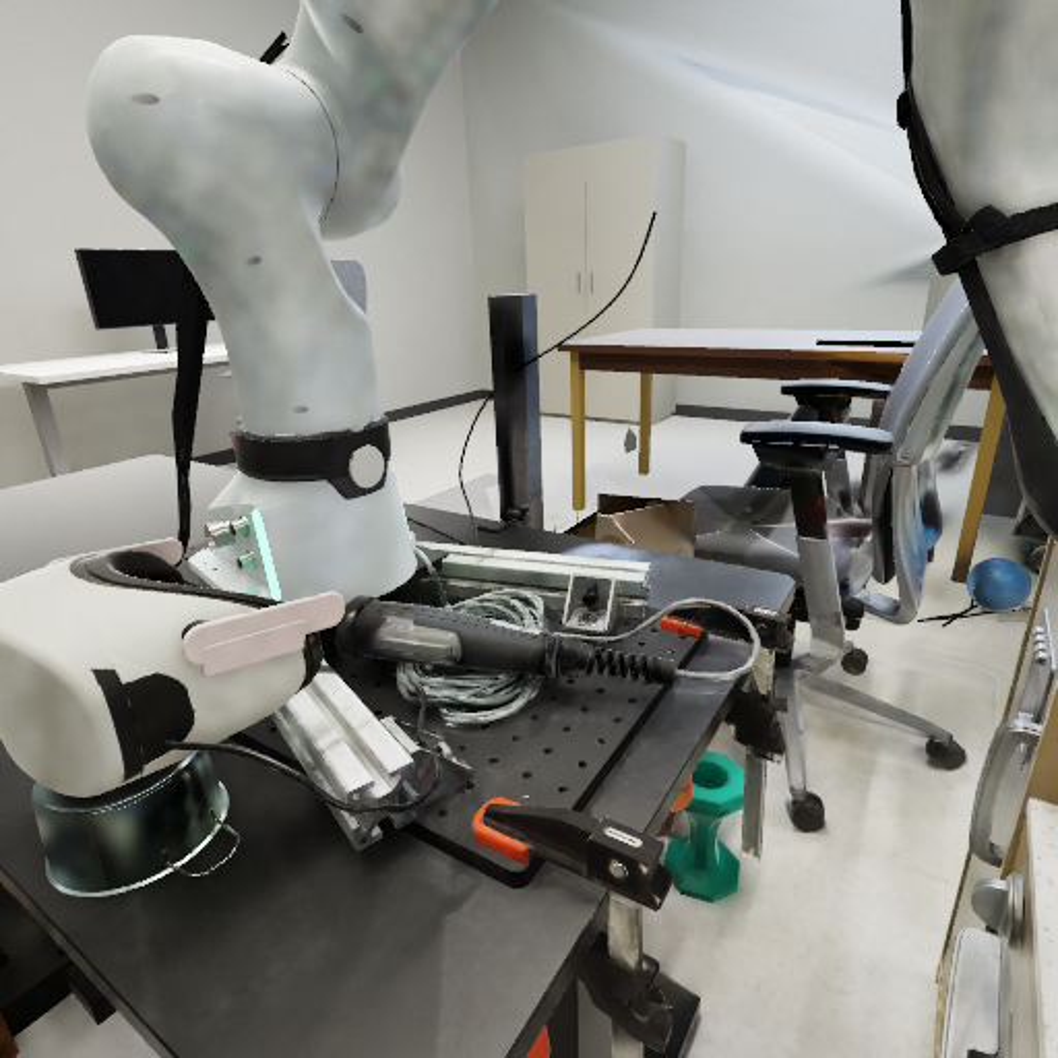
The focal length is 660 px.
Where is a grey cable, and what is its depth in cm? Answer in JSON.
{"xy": [470, 689], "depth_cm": 47.3}
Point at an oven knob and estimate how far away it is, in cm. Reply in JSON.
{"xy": [997, 897], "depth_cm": 52.8}
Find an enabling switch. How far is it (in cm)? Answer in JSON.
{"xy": [389, 631], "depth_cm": 48.2}
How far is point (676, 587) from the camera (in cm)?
66.5
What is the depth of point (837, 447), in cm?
103.0
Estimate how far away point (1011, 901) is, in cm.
51.3
